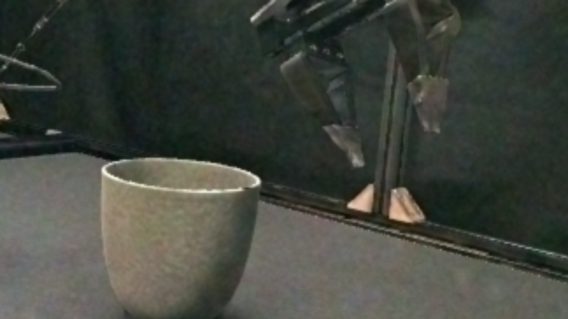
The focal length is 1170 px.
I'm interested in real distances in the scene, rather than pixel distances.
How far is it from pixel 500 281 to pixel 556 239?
0.081 m

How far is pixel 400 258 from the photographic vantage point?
100.6 centimetres

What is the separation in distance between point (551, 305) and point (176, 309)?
1.042ft

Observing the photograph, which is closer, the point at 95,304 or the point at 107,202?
the point at 107,202

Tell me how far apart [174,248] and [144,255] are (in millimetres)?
20

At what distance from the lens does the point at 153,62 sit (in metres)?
1.295

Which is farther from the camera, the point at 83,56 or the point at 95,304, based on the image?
the point at 83,56

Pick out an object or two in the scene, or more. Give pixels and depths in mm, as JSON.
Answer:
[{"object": "grey cup", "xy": [204, 216], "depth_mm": 733}]

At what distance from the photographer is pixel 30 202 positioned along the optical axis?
42.60 inches

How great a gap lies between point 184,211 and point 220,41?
526 millimetres

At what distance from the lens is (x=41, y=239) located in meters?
0.957

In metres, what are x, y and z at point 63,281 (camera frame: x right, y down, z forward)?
(-0.160, 0.089, 0.848)

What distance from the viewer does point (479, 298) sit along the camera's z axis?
90.5 centimetres

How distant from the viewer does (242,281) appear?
0.891m

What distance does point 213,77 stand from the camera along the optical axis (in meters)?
1.242

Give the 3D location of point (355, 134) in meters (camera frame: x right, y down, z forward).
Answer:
(0.045, -0.016, 0.734)

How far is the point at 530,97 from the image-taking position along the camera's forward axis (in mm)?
1013
